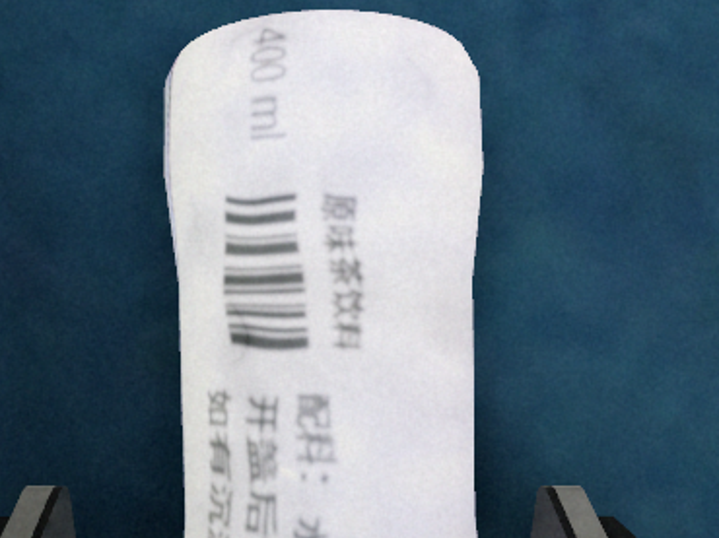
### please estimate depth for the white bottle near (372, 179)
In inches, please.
5.3 in

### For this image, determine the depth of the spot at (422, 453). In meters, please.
0.137 m

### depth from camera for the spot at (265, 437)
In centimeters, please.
13.4 cm

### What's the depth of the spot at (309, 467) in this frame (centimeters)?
13.2 cm

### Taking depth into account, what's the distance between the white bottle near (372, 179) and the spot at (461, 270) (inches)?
1.0 in

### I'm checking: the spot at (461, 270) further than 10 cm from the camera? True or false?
True

